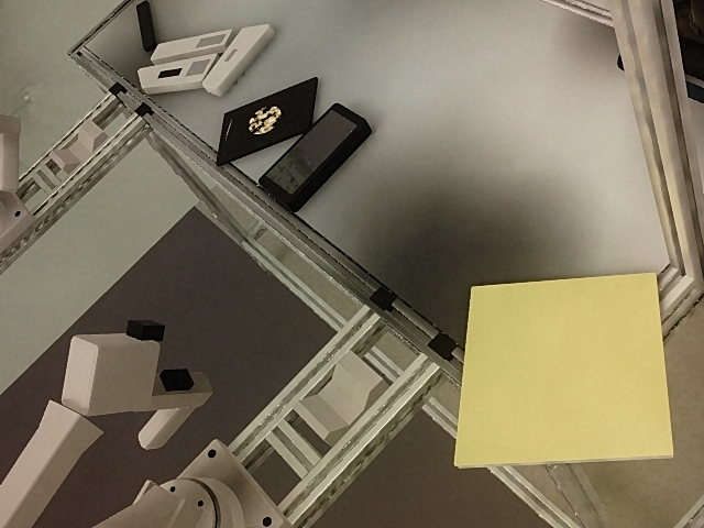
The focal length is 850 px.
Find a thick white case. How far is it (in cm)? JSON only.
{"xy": [237, 58], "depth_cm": 131.1}
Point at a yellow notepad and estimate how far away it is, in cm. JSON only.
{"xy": [605, 374], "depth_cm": 80.5}
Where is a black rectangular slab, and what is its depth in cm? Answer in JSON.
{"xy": [339, 127], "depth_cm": 112.6}
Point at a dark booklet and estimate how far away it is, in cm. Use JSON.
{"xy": [267, 114], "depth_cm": 122.7}
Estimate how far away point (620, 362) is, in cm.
80.6
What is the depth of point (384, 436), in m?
0.905
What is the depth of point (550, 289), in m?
0.879
